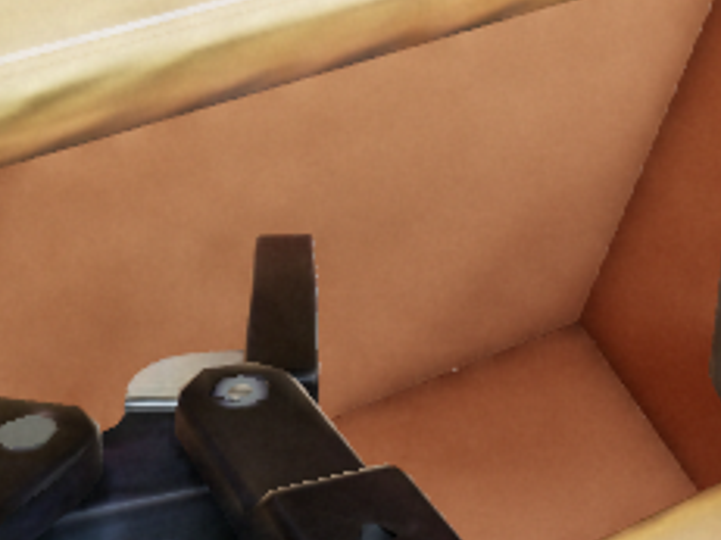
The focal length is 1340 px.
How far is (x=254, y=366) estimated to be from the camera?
0.411 ft

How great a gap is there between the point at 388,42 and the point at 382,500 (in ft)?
0.329

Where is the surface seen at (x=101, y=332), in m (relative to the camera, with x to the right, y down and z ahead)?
(-0.089, 0.021, 0.462)

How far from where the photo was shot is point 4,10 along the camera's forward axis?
0.522 feet

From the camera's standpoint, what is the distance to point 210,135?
40.7cm

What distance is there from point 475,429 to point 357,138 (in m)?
0.206

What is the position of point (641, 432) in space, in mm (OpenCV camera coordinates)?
(129, 74, 615)

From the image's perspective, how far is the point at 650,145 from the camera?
0.544 metres

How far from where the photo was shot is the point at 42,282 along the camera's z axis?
1.392 feet

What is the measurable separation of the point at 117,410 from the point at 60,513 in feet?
1.325

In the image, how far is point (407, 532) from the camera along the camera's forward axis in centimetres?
9.5

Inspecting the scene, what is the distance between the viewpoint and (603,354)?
637 millimetres

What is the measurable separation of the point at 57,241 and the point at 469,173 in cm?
15.9

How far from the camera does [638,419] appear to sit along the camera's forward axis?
0.618 meters

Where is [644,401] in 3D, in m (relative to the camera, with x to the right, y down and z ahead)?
(0.131, 0.060, 0.617)

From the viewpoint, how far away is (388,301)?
0.542 meters
